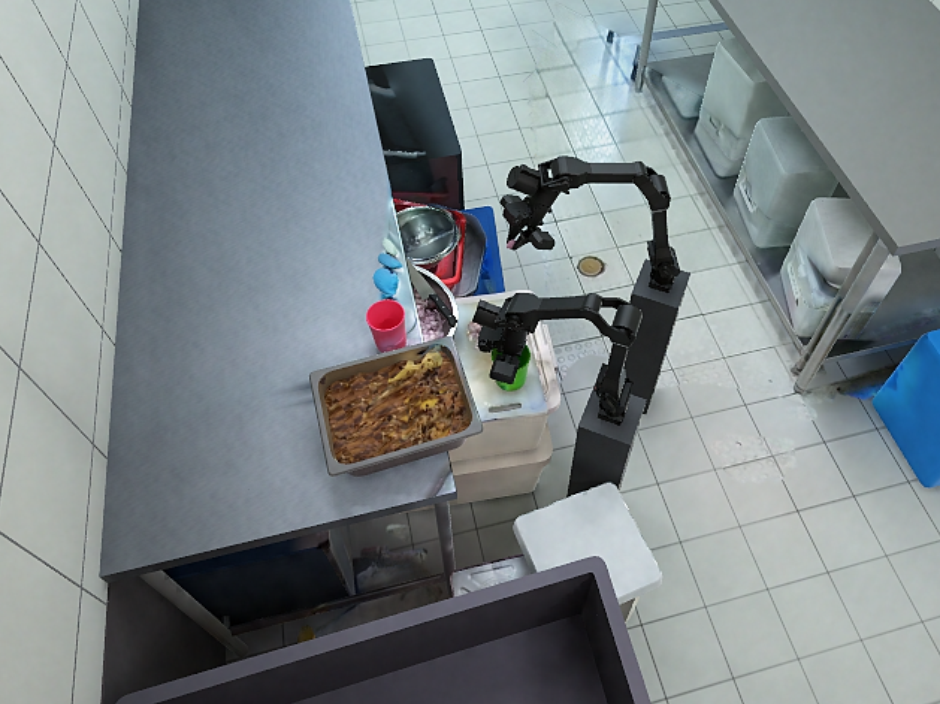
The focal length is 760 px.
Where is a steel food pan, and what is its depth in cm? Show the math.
Location: (441, 344)
Endpoints: (320, 428), (470, 388)
Apparent size = √((470 − 320)² + (428 − 388)²) = 155 px
True size ≈ 32.3 cm
Depth = focal length × true size / apparent size = 760 × 32.3 / 155 = 158.4 cm
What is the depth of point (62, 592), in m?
1.34
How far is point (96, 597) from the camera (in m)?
1.46
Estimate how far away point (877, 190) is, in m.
2.18
